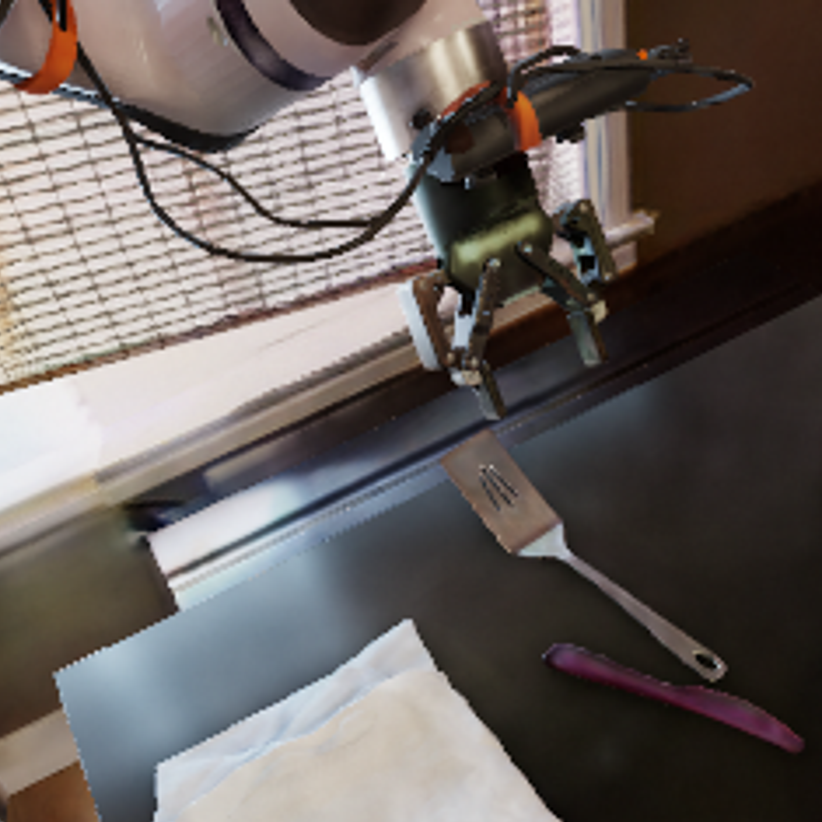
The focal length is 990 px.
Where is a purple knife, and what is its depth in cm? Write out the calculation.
Position in the image: (778, 736)
Opposite edges: (549, 649), (797, 736)
Apparent size = sqrt((797 - 549)**2 + (736 - 649)**2) = 263 px
Real size ~ 17.1 cm
Distance from the camera = focal length * real size / apparent size = 990 * 17.1 / 263 = 64.4 cm
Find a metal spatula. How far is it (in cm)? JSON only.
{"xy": [533, 522], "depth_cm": 80.3}
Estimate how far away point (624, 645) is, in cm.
71.4
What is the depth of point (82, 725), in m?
0.765
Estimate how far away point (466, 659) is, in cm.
73.4
